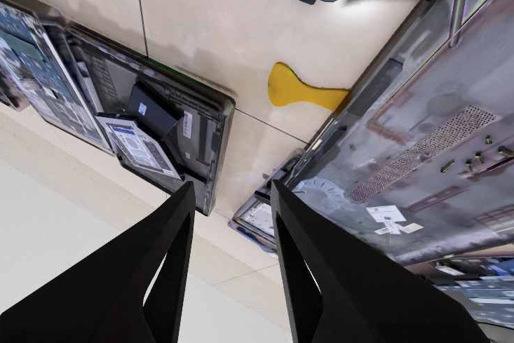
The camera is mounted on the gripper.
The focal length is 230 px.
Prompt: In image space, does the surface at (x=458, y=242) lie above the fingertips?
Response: No.

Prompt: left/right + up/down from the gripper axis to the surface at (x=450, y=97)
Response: The in-plane displacement from the gripper axis to the surface at (x=450, y=97) amounts to 6.4 inches to the right and 0.8 inches up.

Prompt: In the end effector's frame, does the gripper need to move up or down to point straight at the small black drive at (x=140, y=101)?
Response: In the gripper's own frame, pointing straight at the small black drive at (x=140, y=101) requires the gripper to move down.

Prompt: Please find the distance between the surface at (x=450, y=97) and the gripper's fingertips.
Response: 7.1 inches from the fingertips.

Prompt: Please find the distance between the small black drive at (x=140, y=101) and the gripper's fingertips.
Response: 9.5 inches from the fingertips.

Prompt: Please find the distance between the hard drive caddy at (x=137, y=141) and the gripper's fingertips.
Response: 12.0 inches from the fingertips.

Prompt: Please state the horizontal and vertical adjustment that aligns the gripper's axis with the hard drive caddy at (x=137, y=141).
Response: You'd move 6.1 inches to the left and 4.3 inches down.

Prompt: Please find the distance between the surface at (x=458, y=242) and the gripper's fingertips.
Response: 12.4 inches from the fingertips.

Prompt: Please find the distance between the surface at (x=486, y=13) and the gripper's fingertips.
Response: 7.0 inches from the fingertips.

